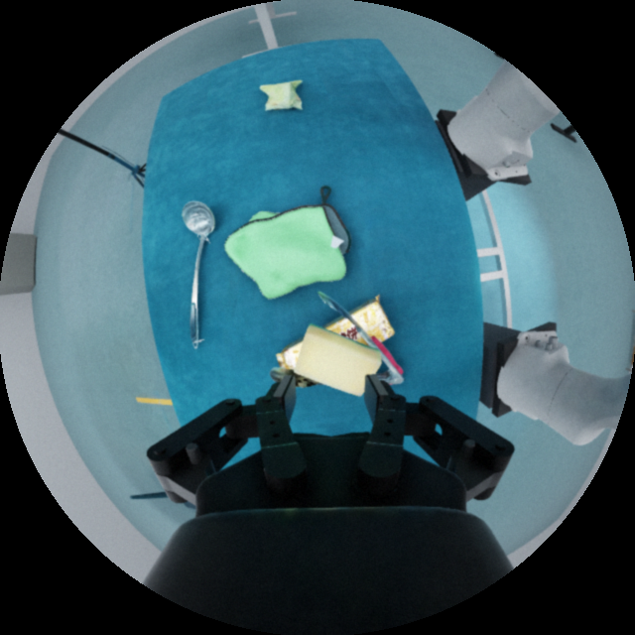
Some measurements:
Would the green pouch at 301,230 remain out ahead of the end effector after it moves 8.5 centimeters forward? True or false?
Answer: true
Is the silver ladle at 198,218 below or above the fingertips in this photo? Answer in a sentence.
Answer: In the photo, the silver ladle at 198,218 is above the fingertips.
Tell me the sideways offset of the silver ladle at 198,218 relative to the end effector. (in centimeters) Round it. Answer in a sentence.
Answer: The arm's lateral step to align the jaws with the silver ladle at 198,218 is 24 centimeters to the left.
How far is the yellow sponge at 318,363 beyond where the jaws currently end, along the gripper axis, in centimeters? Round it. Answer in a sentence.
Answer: Moving straight along its axis, the tool tip reaches the level of the yellow sponge at 318,363 after 13 centimeters.
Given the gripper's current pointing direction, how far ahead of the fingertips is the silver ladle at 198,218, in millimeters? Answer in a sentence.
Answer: To be level with the silver ladle at 198,218, the gripper must still advance 203 millimeters.
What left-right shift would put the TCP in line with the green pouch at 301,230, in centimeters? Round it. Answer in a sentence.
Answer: The lateral move that lines the hand up with the green pouch at 301,230 is 4 centimeters to the left.
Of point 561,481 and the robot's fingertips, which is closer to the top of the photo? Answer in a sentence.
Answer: The robot's fingertips are closer to the top edge than point 561,481.
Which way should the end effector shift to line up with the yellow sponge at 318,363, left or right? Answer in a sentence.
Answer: Relative to the gripper, the yellow sponge at 318,363 is on the left.
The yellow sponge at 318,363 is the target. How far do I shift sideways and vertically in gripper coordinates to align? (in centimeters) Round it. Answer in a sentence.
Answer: To line the gripper up with the yellow sponge at 318,363 in its own frame, it should move 1 centimeter to the left and 2 centimeters down.
